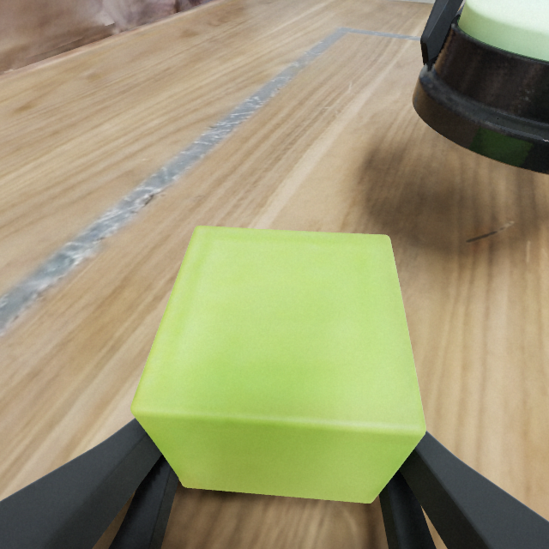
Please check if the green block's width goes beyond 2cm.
Yes
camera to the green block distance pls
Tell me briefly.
8.2cm from the camera.
